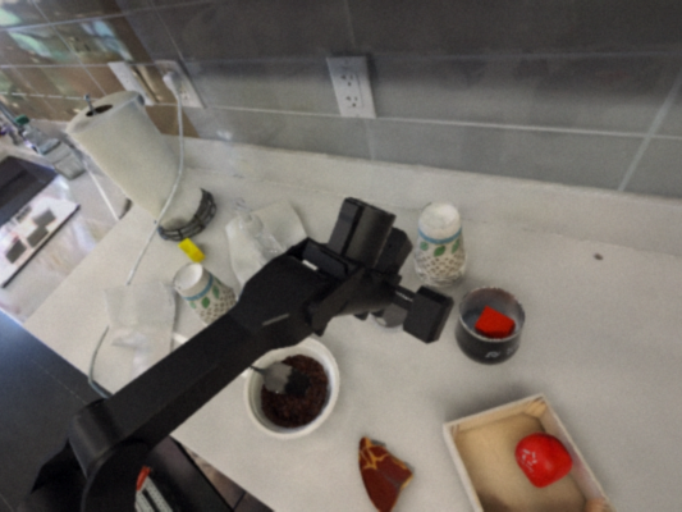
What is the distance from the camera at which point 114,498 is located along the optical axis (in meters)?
0.238

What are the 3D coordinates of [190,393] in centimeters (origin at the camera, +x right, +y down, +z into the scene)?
(-11.3, 10.3, 26.5)

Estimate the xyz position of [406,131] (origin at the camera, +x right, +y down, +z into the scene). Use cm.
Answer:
(11.4, -22.1, 65.4)

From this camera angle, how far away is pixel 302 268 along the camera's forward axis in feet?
1.110

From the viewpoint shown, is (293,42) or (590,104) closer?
(590,104)

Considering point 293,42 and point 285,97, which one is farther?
point 285,97

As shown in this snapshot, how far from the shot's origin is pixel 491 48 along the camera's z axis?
0.490 metres

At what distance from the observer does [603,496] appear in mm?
411

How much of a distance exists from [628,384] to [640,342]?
0.069 metres

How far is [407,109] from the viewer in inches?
24.30

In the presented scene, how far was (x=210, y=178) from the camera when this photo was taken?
40.37 inches

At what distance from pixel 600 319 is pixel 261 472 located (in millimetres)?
565

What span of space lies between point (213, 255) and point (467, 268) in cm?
55.7

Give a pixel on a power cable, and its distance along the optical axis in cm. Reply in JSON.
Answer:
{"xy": [172, 85], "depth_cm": 77.7}

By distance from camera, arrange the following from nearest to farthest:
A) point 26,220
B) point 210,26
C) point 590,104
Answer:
point 590,104, point 210,26, point 26,220

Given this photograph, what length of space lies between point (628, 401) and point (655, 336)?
110 mm

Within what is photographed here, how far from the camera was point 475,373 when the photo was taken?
0.571 m

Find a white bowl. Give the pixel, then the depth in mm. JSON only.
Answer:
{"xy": [330, 364], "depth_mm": 567}

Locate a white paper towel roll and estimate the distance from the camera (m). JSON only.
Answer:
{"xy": [142, 165], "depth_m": 0.730}

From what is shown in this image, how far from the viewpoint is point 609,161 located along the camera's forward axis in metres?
0.549
